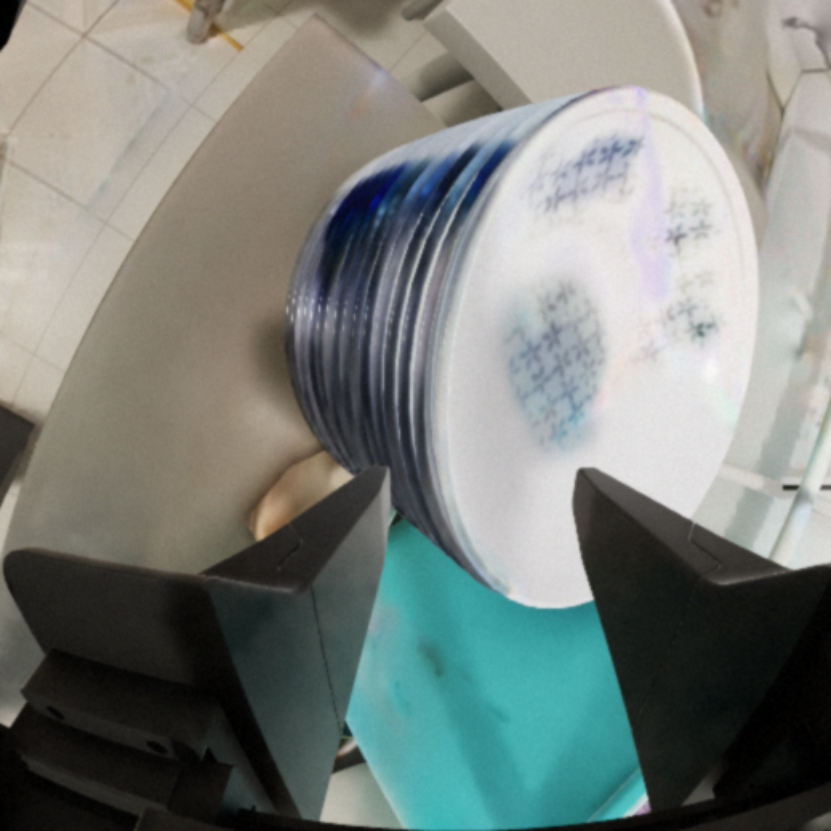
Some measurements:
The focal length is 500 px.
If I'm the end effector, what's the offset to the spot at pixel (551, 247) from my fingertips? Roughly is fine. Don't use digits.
Four centimetres to the right, five centimetres up, fifteen centimetres forward
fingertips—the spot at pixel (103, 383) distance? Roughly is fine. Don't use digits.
Twenty-seven centimetres
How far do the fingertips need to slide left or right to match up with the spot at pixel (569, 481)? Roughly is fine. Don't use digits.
Six centimetres to the right
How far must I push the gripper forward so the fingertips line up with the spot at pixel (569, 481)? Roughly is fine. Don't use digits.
Fourteen centimetres
